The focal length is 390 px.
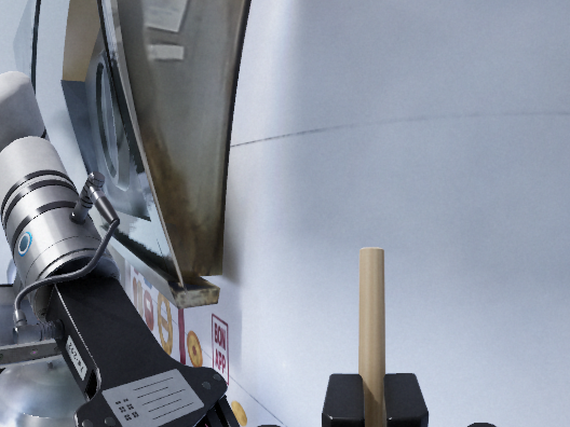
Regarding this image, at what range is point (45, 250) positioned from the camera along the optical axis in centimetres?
18.4

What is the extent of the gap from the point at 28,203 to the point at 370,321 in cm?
21.4

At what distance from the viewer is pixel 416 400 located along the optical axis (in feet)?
0.216

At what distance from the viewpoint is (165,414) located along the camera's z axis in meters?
0.151

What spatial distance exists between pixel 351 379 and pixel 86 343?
136mm

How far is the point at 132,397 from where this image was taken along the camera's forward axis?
149 millimetres

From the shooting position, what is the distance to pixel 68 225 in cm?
19.9

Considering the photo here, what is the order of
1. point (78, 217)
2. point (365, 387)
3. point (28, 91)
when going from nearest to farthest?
1. point (365, 387)
2. point (78, 217)
3. point (28, 91)

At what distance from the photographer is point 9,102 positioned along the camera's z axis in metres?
0.245

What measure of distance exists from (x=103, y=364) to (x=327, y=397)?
0.127 m

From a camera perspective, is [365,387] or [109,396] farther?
[109,396]

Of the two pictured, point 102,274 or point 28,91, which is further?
point 28,91

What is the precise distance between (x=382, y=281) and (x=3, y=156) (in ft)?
0.895

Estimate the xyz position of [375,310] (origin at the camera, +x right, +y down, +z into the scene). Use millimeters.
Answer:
(19, 21, 81)

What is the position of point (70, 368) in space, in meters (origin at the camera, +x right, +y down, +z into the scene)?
(-0.109, 0.070, 0.166)

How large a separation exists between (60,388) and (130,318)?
0.442m

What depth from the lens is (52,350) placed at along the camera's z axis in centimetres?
25.0

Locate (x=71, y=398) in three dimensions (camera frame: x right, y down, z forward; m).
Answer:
(-0.329, 0.250, 0.482)

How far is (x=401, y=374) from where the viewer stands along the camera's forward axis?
0.255 ft

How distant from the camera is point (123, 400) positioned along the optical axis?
5.70 inches

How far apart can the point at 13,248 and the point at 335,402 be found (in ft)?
0.700

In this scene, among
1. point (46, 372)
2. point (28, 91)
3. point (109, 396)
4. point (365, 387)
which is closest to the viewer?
point (365, 387)
